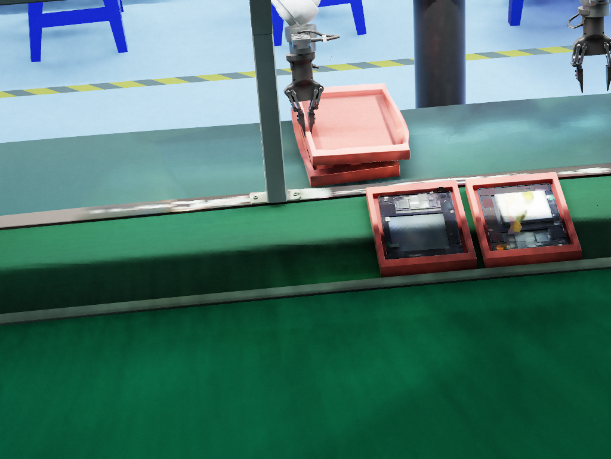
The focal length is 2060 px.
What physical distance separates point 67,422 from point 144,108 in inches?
103.03

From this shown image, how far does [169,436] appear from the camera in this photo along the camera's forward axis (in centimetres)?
406.3

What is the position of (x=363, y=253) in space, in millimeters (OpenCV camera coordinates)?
(129, 52, 4569)

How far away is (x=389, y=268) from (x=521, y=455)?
0.66m

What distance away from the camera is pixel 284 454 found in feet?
13.12

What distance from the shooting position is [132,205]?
15.635 ft

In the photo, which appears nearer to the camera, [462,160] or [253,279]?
[253,279]

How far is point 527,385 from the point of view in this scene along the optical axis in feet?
13.58

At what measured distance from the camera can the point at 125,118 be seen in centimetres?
656.8

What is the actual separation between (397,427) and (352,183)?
90.2 centimetres

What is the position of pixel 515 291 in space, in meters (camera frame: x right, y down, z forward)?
(0.450, 0.133, 4.408)

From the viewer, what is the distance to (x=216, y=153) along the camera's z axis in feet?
16.21

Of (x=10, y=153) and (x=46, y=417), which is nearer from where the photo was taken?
(x=46, y=417)

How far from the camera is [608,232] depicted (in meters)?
4.59

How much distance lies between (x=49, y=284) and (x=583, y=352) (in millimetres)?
1180

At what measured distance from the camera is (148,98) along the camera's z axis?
666.8 centimetres

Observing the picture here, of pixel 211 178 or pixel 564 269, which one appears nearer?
pixel 564 269
